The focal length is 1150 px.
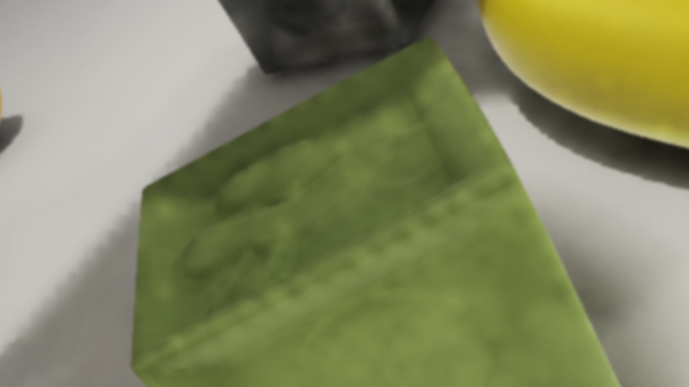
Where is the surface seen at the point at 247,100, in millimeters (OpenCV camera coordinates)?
(-29, -28, 351)

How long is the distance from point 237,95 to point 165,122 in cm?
2.7

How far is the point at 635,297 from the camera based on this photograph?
19.4 centimetres

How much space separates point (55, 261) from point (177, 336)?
18.7 cm

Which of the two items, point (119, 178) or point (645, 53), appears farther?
point (119, 178)

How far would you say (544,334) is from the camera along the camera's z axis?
15.4 centimetres

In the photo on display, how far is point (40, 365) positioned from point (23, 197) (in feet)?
0.358

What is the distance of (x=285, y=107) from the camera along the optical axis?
33.3cm

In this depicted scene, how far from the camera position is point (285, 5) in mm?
340

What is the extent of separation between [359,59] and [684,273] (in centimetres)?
16.2

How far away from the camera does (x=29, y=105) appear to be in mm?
452

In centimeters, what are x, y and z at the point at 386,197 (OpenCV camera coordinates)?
(0.6, 0.1, 15.5)

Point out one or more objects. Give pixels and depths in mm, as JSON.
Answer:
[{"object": "light green block", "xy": [364, 281], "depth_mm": 147}]

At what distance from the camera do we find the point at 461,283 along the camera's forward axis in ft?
0.492

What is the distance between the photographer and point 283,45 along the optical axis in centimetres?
35.1

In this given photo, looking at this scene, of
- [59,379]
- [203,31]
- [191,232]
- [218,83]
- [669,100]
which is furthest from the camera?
[203,31]

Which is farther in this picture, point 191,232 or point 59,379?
point 59,379

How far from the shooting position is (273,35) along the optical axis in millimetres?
350
